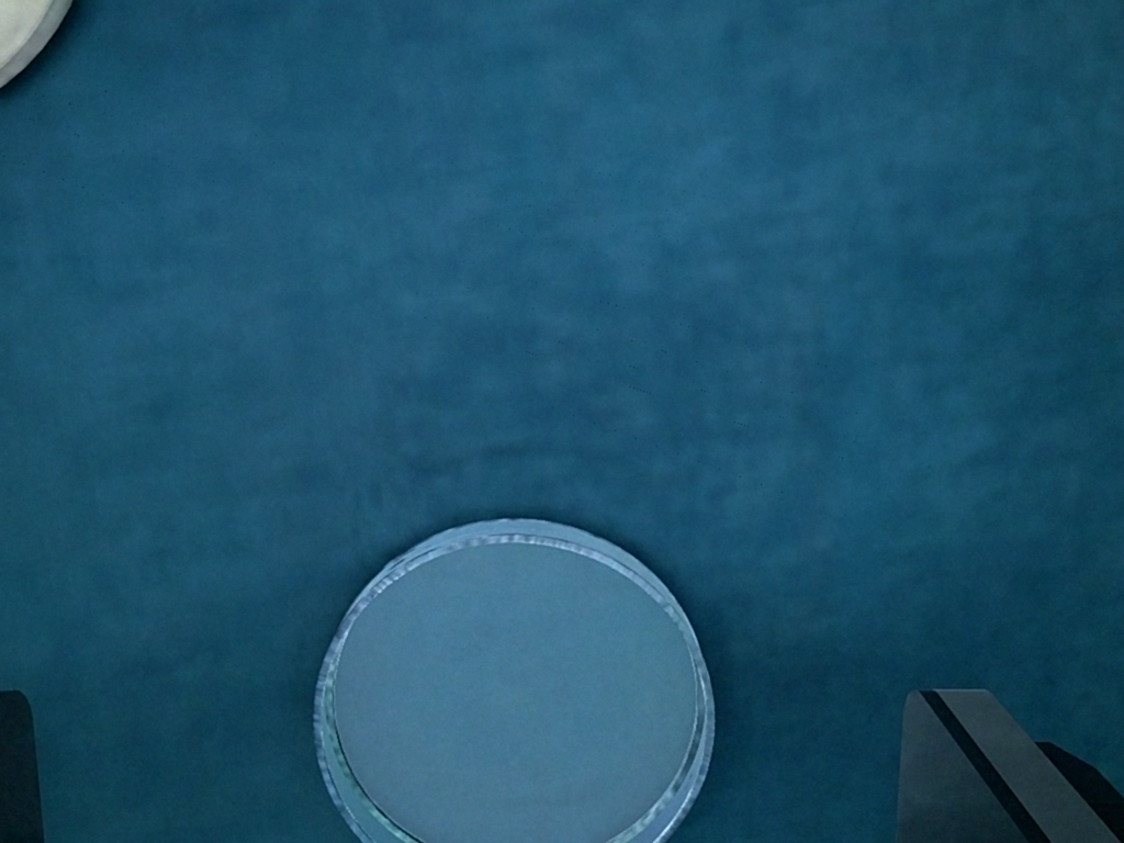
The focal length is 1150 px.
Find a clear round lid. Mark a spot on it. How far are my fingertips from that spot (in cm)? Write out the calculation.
Where the fingertips would meet: pixel (473, 751), depth: about 11.9 cm
Clear round lid: pixel (524, 636), depth: about 17.9 cm
Forward = object depth - fingertip depth = 17.9 - 11.9 = 6.0 cm
Right of the fingertips: about 0.3 cm
Down from the fingertips: about -0.1 cm
Total distance = sqrt(forward^2 + right^2 + down^2) = sqrt(6.0^2 + 0.3^2 + (-0.1)^2) = 6.0 cm
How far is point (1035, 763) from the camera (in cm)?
9.4
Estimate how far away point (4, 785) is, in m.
0.11
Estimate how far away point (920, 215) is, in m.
0.17
